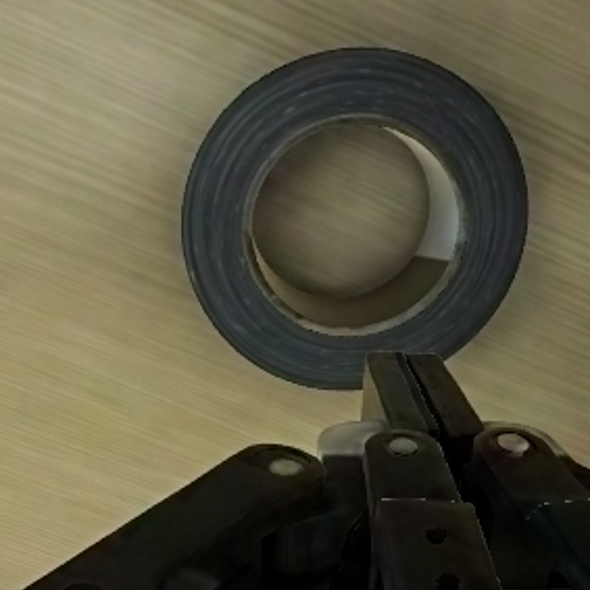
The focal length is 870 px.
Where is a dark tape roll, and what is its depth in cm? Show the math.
Position in the image: (267, 126)
Edges: (181, 218), (526, 218)
Size in pixels = 526 - 181 = 345 px
Physical size ≈ 12.7 cm
Depth = focal length × physical size / size in pixels = 870 × 12.7 / 345 = 32.0 cm
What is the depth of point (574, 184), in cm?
36.1
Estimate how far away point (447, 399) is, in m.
0.15
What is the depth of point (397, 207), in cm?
36.4
